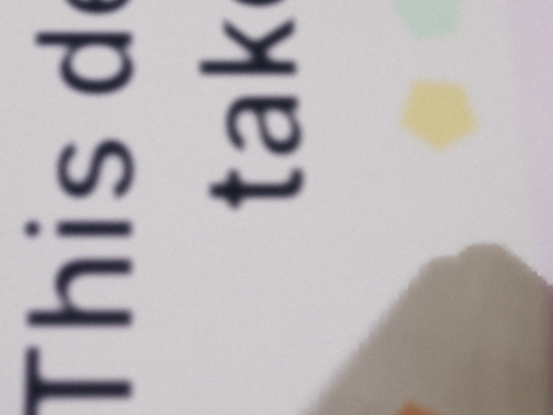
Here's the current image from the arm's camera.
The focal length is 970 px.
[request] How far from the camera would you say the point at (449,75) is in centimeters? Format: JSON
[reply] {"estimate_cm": 10.7}
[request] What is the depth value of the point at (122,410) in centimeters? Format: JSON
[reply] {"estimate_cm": 9.1}
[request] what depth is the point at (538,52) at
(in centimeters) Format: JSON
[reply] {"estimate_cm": 11.0}
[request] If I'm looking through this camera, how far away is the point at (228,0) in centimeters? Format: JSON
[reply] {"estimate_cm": 10.7}
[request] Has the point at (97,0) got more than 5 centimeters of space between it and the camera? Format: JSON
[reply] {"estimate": true}
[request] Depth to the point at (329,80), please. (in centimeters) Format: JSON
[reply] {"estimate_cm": 10.5}
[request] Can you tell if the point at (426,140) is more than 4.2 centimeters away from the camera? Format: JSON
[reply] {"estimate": true}
